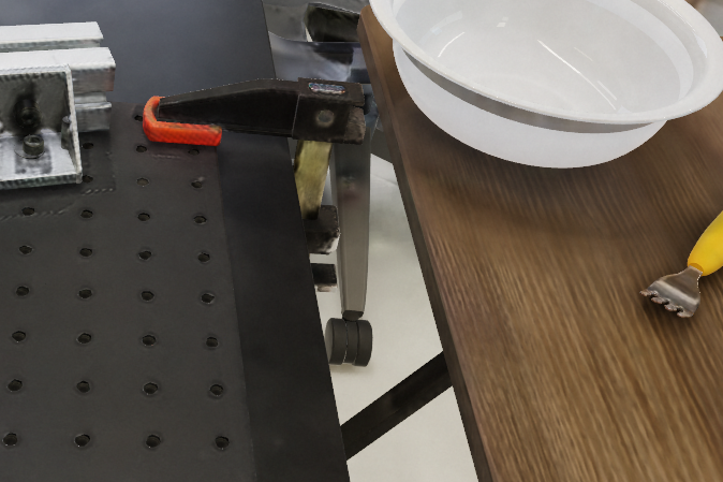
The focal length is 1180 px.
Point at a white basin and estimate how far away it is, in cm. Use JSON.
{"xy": [490, 73], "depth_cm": 75.5}
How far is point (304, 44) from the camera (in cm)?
126.9
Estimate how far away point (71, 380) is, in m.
0.448
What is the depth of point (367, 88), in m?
1.633
